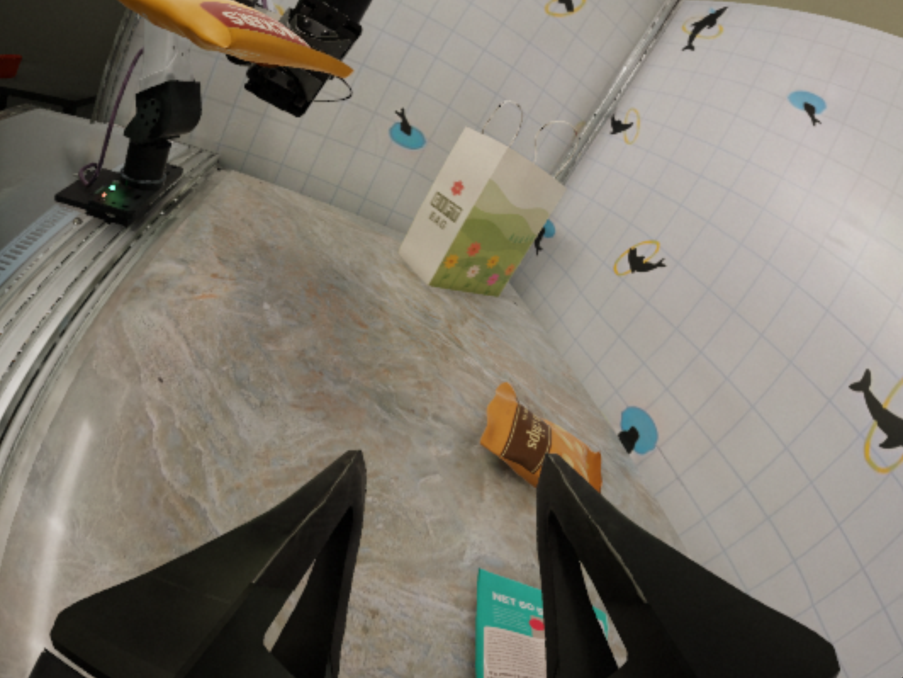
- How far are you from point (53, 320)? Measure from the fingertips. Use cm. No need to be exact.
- The distance from the fingertips to point (53, 320) is 35 cm.
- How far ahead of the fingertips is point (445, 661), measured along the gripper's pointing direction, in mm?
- The forward offset of point (445, 661) from the gripper's fingertips along the tool axis is 13 mm.
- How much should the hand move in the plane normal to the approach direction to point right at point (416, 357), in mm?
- The in-plane displacement from the gripper axis to point (416, 357) amounts to 51 mm left and 151 mm down.
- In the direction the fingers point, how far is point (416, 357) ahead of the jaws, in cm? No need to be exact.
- Along the gripper's pointing direction, point (416, 357) lies ahead of the fingertips by 34 cm.
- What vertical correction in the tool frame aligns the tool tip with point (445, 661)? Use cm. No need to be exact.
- The up/down offset of point (445, 661) from the tool axis, in the gripper frame, is 20 cm down.
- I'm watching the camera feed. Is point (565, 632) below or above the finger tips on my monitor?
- In the photo, point (565, 632) is below the finger tips.
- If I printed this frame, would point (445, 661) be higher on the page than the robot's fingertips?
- No.
